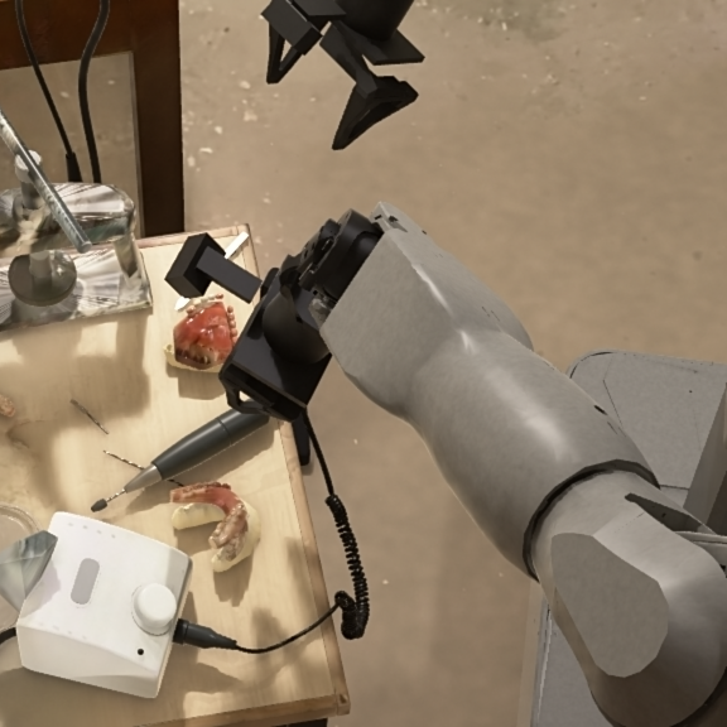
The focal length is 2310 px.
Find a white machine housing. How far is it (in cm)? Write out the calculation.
Location: (87, 630)
Endpoints: (51, 520), (157, 695)
Span in the image = sqrt((157 - 51)**2 + (695 - 520)**2) = 205 px
Actual span ~ 15.6 cm
Distance from the camera = focal length * actual span / span in the image = 2310 * 15.6 / 205 = 175.8 cm
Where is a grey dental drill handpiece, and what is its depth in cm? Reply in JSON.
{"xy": [200, 443], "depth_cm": 188.0}
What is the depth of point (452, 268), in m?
1.543
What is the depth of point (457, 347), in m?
1.453
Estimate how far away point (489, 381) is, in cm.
141.4
